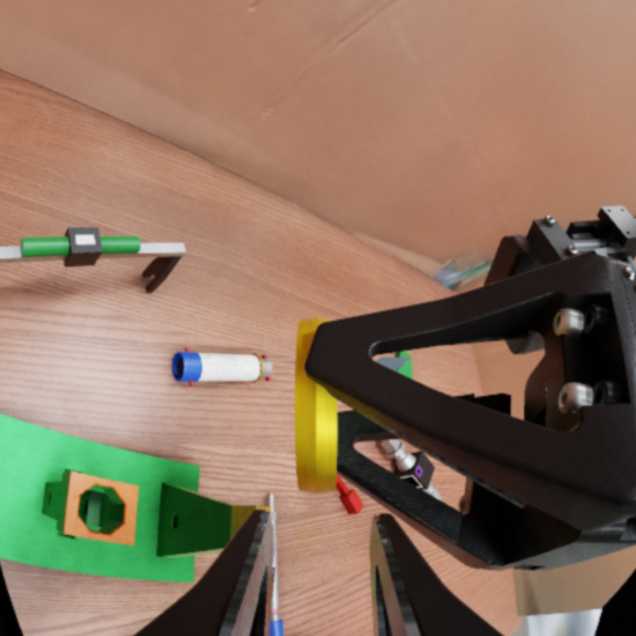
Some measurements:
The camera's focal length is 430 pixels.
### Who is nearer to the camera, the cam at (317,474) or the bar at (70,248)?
Of the bar at (70,248) and the cam at (317,474), the one nearer the lens is the cam.

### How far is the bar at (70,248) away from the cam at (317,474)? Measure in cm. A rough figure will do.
The distance of the bar at (70,248) from the cam at (317,474) is about 27 cm.

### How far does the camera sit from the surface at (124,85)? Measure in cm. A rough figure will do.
The distance between the lens and the surface at (124,85) is 42 cm.

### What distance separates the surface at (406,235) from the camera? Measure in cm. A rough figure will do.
The distance from the camera to the surface at (406,235) comes out to 76 cm.

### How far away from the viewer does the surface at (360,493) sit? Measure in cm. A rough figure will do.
From the lens, the surface at (360,493) is about 53 cm away.

